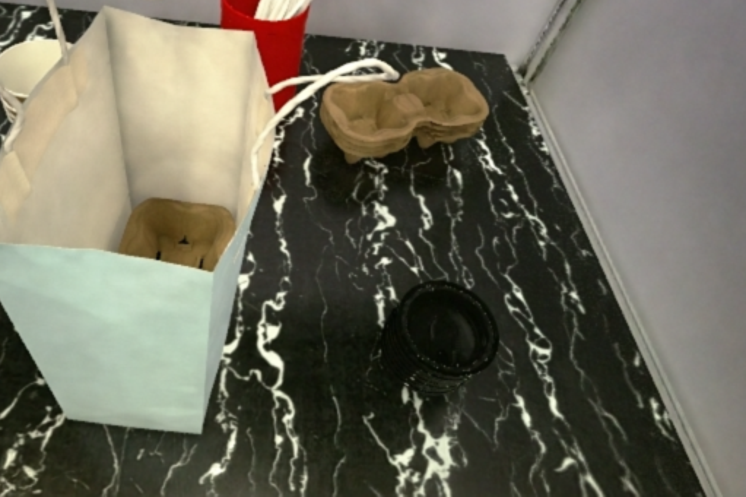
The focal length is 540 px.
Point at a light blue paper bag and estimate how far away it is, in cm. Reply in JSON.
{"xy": [113, 86], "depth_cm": 44.2}
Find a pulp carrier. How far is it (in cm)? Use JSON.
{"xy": [409, 107], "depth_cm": 67.1}
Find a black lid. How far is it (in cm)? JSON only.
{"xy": [434, 310], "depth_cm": 50.1}
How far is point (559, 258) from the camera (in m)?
0.639
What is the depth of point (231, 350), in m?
0.510
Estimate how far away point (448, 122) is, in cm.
66.1
